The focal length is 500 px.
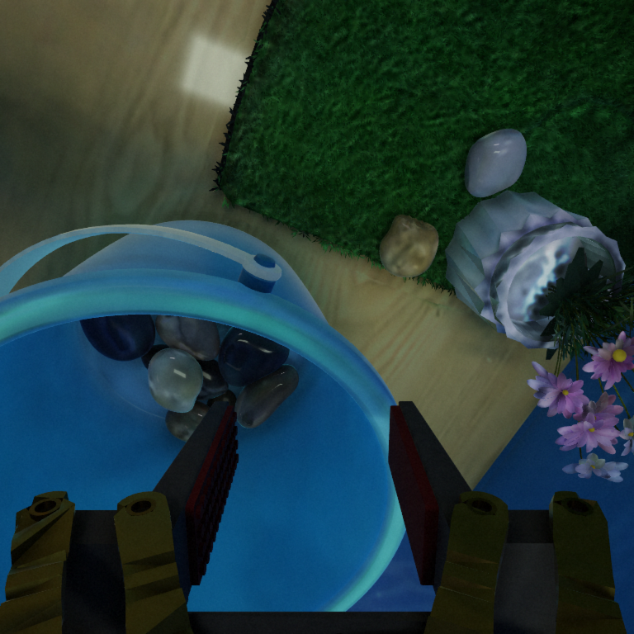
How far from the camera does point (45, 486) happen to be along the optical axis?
0.284 meters

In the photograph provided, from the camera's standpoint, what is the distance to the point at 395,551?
232 mm

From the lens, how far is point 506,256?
0.297 metres

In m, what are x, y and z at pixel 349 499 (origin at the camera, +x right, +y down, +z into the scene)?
(0.018, 0.098, 0.268)

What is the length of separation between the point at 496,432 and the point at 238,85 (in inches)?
13.97

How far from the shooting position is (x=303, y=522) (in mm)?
294

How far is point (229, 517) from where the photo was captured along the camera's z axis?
323mm

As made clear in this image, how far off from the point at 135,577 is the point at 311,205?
27.6cm

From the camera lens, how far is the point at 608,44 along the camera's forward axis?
0.314m

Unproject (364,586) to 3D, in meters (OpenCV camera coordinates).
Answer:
(0.023, 0.130, 0.240)

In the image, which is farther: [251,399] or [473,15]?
[251,399]

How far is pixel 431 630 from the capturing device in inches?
2.93

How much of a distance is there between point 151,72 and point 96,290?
0.622 ft

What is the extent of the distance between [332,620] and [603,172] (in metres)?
0.367

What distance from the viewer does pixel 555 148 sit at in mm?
338

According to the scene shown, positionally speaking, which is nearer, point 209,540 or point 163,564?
point 163,564

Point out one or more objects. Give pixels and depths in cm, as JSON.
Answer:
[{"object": "pale grey pebble", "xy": [177, 367], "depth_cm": 33.0}, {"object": "white pot", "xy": [551, 271], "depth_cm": 32.1}, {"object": "wrinkled pebble", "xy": [415, 244], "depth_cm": 32.7}, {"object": "long brown pebble", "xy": [253, 395], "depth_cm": 36.2}, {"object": "pale lavender-grey pebble", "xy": [503, 164], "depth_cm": 31.3}]

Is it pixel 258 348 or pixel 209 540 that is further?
pixel 258 348
